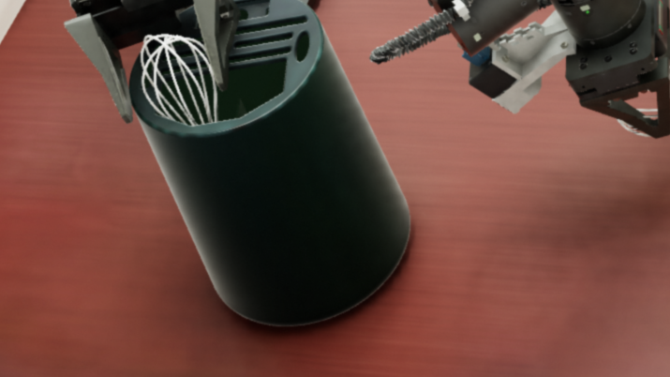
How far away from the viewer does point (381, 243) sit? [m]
about 1.87 meters
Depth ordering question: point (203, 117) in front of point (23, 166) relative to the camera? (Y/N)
Y
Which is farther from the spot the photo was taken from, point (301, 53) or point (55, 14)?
point (55, 14)
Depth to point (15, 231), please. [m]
about 2.07 meters
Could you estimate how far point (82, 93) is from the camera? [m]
about 2.16 meters
